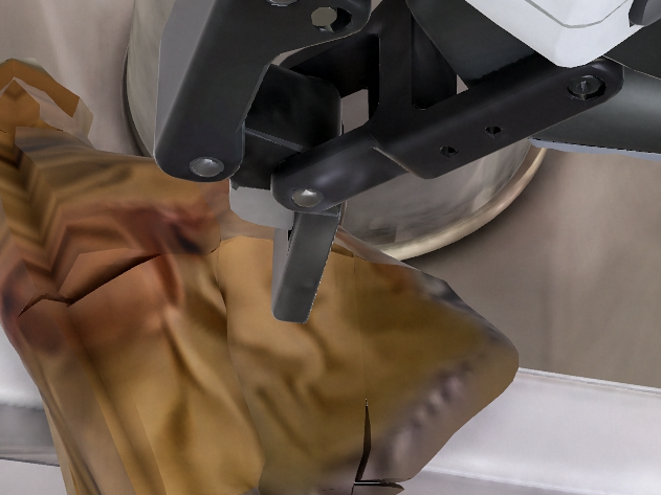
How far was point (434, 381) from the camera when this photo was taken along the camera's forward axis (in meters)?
0.66

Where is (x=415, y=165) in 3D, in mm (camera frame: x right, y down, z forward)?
(14, -13, 500)

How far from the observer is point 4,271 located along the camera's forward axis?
0.66m

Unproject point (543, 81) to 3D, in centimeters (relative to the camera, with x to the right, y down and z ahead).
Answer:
(3.3, -2.6, 48.2)

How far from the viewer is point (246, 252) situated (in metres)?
0.67

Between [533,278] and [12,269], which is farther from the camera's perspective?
[533,278]

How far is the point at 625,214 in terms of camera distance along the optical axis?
1022 millimetres

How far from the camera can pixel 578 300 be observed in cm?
104.2

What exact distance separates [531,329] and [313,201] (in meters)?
0.54

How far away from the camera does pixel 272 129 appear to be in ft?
1.68

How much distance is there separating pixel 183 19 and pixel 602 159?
0.57 meters

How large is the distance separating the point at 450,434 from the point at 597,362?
0.36 meters

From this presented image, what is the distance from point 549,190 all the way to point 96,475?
46.0 centimetres

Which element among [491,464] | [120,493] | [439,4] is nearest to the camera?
[439,4]

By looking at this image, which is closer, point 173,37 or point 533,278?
point 173,37

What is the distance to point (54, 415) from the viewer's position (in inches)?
25.95

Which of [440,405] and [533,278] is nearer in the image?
[440,405]

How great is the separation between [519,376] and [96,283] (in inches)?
4.22

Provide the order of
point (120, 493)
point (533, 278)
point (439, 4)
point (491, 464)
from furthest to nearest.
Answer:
point (533, 278) → point (491, 464) → point (120, 493) → point (439, 4)

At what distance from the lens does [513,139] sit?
494 millimetres

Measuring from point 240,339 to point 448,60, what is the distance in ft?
0.60

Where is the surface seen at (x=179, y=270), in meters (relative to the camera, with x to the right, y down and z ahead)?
(-0.032, 0.005, 0.657)

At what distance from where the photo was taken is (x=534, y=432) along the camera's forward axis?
0.70 metres
